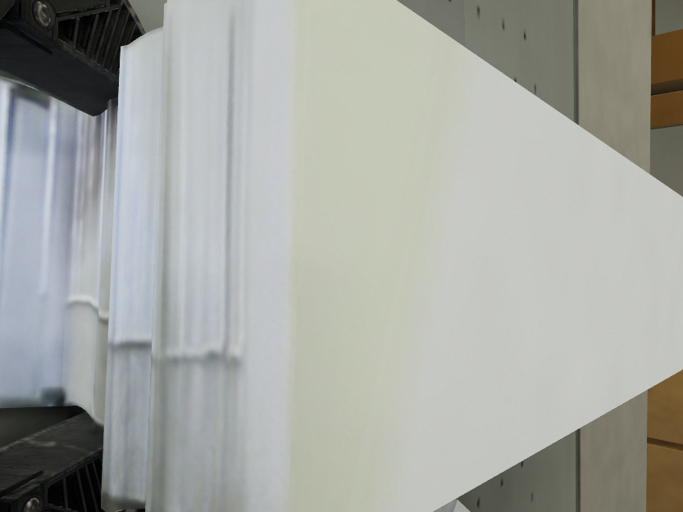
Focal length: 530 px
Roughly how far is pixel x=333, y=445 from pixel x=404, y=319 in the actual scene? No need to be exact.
3cm
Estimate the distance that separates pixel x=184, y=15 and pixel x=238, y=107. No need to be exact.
2cm
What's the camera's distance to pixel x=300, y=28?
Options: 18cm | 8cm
8cm
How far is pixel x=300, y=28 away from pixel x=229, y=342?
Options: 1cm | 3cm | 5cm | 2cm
5cm
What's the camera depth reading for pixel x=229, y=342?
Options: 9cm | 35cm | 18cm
9cm
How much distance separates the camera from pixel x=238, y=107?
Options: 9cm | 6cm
9cm
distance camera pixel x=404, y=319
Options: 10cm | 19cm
10cm
